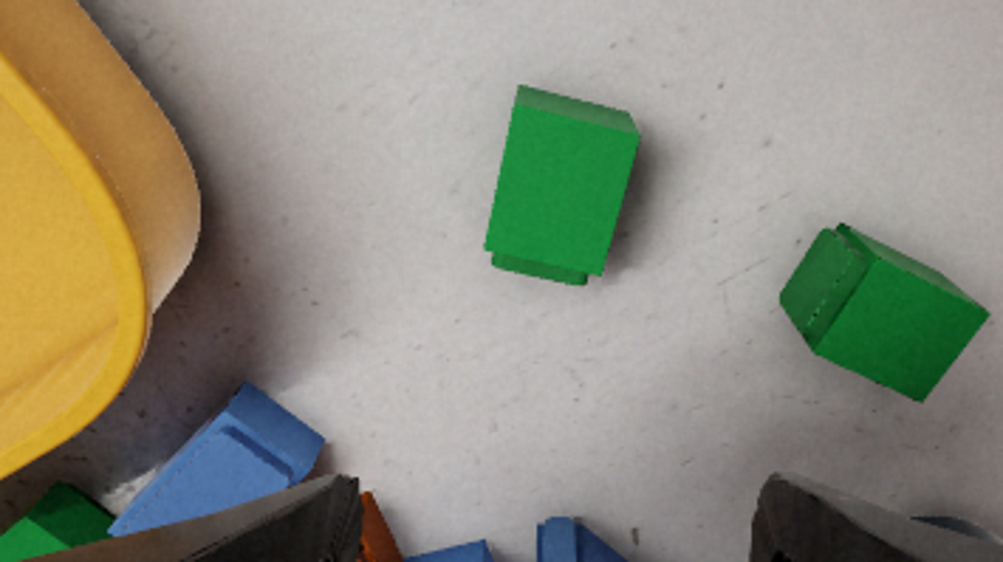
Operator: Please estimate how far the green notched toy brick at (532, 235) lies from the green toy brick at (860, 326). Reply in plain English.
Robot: Just about 3.7 inches.
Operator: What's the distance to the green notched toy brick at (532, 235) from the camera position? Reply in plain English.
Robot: Around 8.0 inches.
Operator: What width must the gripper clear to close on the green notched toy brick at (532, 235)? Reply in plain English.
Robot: Something like 1.2 inches.
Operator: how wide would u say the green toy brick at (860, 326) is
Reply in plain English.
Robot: Probably around 2.0 inches.
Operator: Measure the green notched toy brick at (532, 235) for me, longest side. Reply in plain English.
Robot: That's around 1.9 inches.
